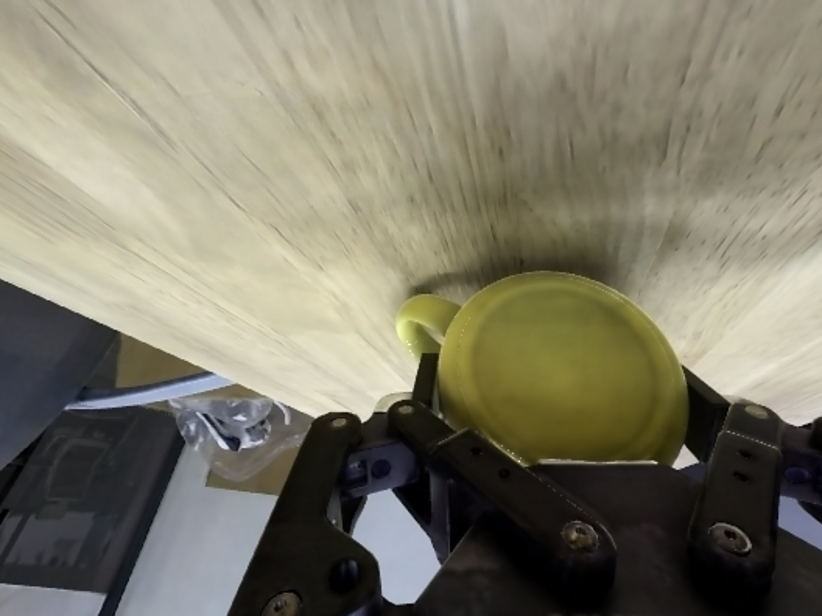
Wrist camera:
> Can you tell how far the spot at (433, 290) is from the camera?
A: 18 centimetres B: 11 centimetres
A
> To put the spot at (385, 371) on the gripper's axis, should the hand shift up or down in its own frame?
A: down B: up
A
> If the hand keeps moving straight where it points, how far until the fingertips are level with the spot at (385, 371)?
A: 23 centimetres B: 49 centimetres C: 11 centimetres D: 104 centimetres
C
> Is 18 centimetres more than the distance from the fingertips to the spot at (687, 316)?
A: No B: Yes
B
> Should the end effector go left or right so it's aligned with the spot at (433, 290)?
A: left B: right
A
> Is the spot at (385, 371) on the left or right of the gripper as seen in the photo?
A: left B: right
A
